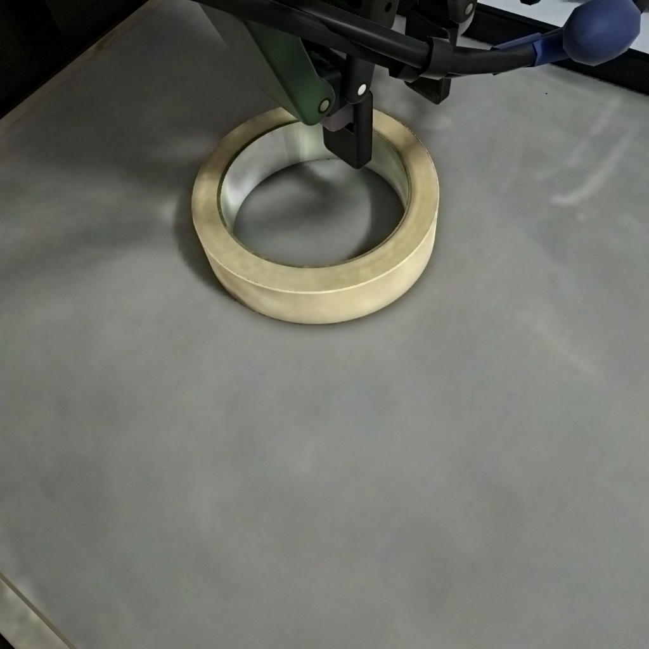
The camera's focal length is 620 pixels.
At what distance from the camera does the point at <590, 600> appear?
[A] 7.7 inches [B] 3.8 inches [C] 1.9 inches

[A]

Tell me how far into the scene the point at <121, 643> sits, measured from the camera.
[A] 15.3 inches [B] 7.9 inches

[B]

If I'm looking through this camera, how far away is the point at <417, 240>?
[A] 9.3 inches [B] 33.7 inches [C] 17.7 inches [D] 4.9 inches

[A]

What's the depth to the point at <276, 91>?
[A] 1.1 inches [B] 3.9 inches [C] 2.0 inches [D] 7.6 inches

[D]

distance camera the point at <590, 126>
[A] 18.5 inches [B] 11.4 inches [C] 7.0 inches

[B]

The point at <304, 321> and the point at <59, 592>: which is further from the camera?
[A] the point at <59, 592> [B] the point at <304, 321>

[B]

